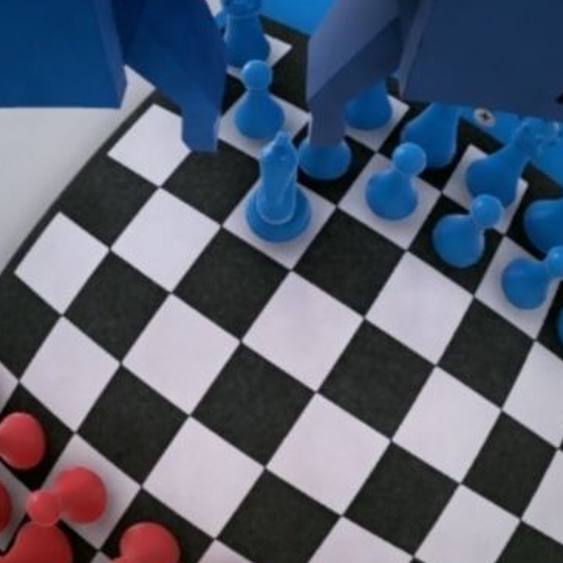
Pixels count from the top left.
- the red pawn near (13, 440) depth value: 3.5 inches
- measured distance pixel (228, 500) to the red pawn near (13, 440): 2.1 inches
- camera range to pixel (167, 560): 3.4 inches
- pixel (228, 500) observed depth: 3.8 inches
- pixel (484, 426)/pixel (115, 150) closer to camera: Pixel (484, 426)
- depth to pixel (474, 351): 4.2 inches
